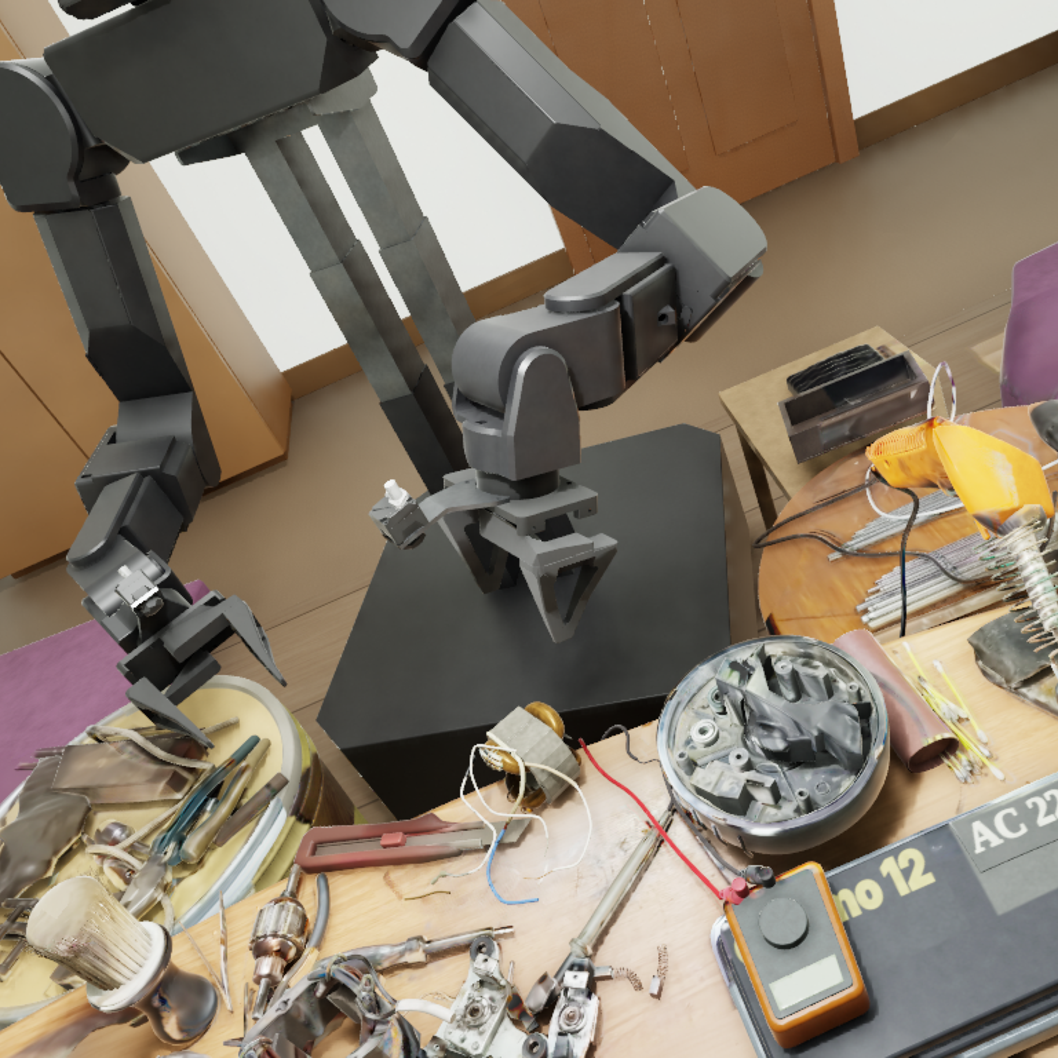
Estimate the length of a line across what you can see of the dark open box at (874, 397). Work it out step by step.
Physical size ≈ 17.4 cm
Opposite edges: (786, 433), (926, 377)
Apparent size = √((926 − 786)² + (433 − 377)²) = 151 px
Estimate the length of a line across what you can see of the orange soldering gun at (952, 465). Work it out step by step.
Physical size ≈ 12.0 cm
Opposite edges: (893, 431), (1046, 520)
Apparent size = √((1046 − 893)² + (520 − 431)²) = 177 px
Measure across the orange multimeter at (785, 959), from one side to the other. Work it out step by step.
Physical size ≈ 5.5 cm
Opposite edges: (748, 974), (847, 936)
Apparent size = √((847 − 748)² + (974 − 936)²) = 106 px
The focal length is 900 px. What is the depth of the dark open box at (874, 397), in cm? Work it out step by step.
Depth = focal length × physical size ÷ apparent size = 900 × 17.4 ÷ 151 = 103.7 cm
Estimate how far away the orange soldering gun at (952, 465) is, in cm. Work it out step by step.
Depth = focal length × physical size ÷ apparent size = 900 × 12.0 ÷ 177 = 61.0 cm
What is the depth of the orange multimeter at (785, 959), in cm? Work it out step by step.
Depth = focal length × physical size ÷ apparent size = 900 × 5.5 ÷ 106 = 46.7 cm
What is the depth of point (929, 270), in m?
2.19
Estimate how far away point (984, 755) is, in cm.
58.3
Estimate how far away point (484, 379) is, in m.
0.56
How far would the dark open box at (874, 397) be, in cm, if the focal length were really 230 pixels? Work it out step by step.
Depth = focal length × physical size ÷ apparent size = 230 × 17.4 ÷ 151 = 26.5 cm
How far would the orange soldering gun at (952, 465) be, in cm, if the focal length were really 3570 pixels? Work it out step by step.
Depth = focal length × physical size ÷ apparent size = 3570 × 12.0 ÷ 177 = 242.0 cm
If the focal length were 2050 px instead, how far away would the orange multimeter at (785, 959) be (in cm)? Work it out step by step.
Depth = focal length × physical size ÷ apparent size = 2050 × 5.5 ÷ 106 = 106.4 cm
